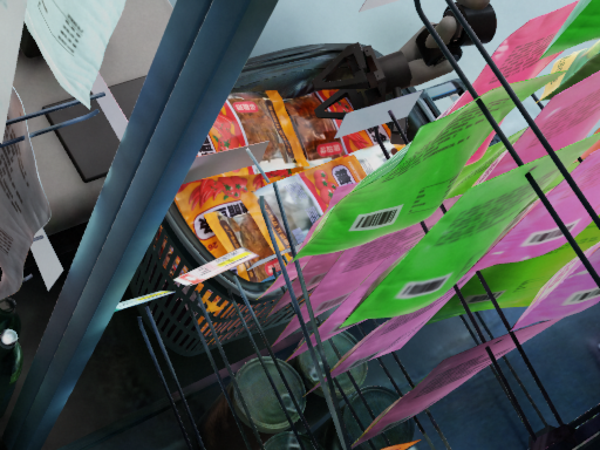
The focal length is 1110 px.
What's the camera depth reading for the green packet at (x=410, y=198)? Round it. 0.9 m.
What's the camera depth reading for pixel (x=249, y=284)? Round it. 1.5 m.
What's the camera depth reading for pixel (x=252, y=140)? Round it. 1.6 m.
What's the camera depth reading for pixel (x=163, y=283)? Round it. 1.7 m.
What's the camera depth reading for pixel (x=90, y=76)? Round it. 0.9 m.
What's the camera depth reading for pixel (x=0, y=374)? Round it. 1.5 m.
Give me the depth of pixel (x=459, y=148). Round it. 0.9 m.
